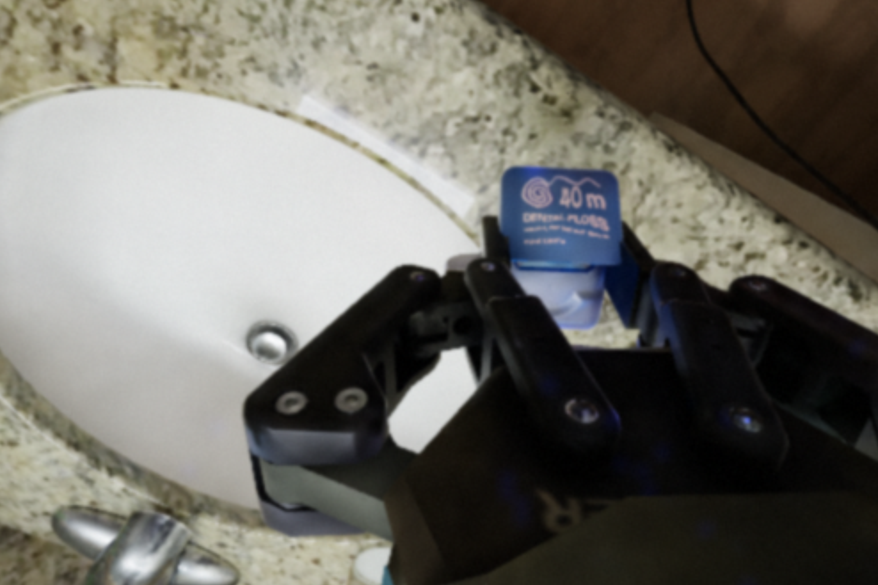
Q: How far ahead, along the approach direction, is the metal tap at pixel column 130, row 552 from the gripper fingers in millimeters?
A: 31 mm.
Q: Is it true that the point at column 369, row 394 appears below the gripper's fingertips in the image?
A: Yes.
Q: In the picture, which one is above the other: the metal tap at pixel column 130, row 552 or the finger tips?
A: In the picture, the finger tips are above the metal tap at pixel column 130, row 552.
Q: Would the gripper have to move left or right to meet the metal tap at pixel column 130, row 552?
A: Left for the metal tap at pixel column 130, row 552.
